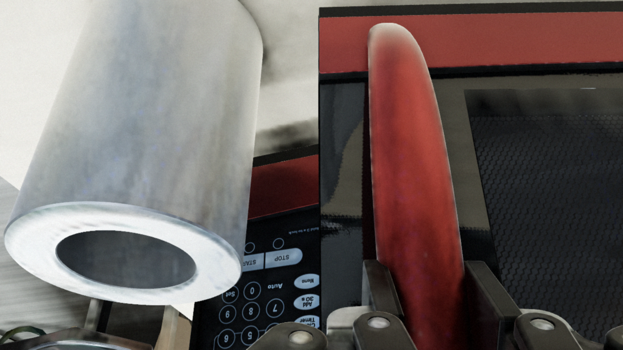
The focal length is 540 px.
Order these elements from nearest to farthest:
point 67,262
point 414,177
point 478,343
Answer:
point 478,343 < point 414,177 < point 67,262

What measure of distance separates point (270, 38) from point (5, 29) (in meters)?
0.162

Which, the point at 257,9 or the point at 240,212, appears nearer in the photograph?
the point at 240,212

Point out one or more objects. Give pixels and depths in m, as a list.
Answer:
- silver metal cylinder (172, 180): 0.224 m

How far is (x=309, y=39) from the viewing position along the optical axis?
334 mm

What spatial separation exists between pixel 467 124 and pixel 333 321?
137 mm

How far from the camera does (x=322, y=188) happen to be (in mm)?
227

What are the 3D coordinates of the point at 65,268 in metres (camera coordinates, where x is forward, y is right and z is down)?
(0.258, -0.117, 0.045)

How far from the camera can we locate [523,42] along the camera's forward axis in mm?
262

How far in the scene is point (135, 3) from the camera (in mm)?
278

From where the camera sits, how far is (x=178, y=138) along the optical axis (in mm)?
236

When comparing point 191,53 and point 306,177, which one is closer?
point 191,53

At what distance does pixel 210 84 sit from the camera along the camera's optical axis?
264mm

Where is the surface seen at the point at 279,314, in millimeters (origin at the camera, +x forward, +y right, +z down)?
(325, -19, 84)

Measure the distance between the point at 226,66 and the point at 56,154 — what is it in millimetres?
93

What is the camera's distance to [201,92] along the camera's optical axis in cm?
25.7

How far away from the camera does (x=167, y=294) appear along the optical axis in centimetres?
28.3

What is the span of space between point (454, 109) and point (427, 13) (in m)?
0.061
